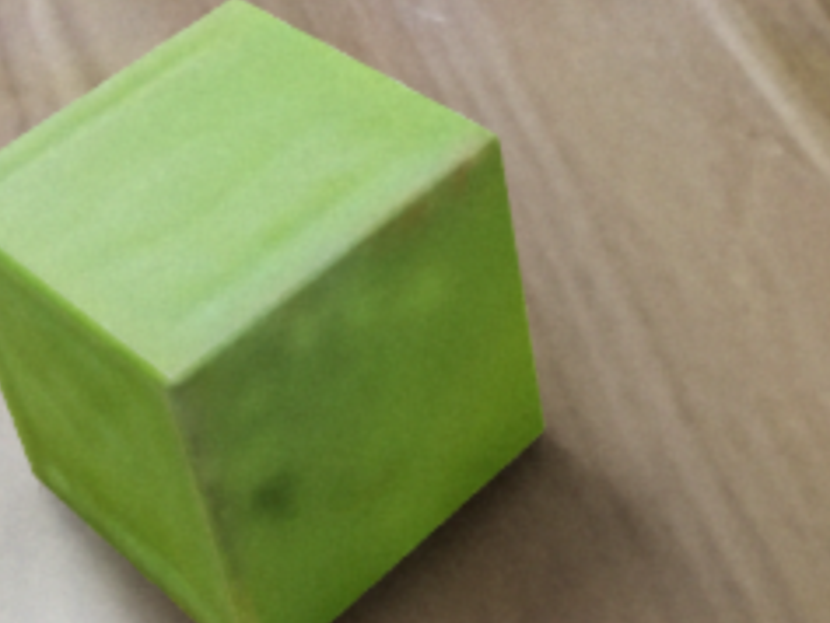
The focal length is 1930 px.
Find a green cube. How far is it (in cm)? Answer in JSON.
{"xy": [201, 383], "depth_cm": 21.9}
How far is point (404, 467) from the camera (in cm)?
25.2
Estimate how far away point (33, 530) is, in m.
0.276
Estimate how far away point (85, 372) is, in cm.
23.7
